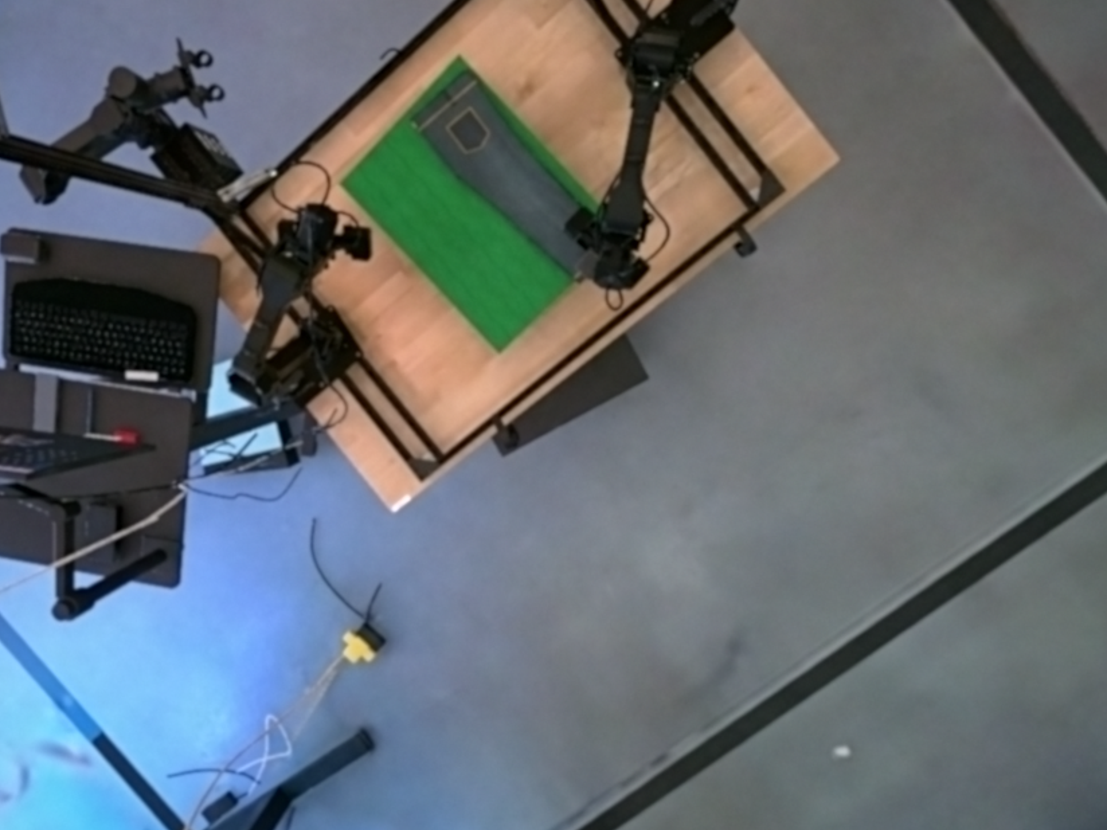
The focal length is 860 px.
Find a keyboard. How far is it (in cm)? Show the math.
Position in the image: (149, 327)
Endpoints: (9, 315), (194, 341)
Span in pixels = √((194 - 9)² + (341 - 315)²) = 187 px
Physical span ≈ 45.2 cm
Distance from the camera = focal length · physical span / span in pixels = 860 · 45.2 / 187 = 207.9 cm
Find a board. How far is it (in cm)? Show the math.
Position in the image: (465, 253)
Endpoints: (399, 119), (562, 293)
Span in pixels = √((562 - 399)² + (293 - 119)²) = 238 px
Physical span ≈ 49.3 cm
Distance from the camera = focal length · physical span / span in pixels = 860 · 49.3 / 238 = 178.1 cm
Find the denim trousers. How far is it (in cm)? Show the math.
Position in the image: (482, 165)
Endpoints: (489, 204), (539, 161)
Span in pixels = √((539 - 489)² + (204 - 161)²) = 66 px
Physical span ≈ 13.2 cm
Distance from the camera = focal length · physical span / span in pixels = 860 · 13.2 / 66 = 172.0 cm
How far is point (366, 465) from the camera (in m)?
1.99
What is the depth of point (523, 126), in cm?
173.7
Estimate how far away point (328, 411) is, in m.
1.99
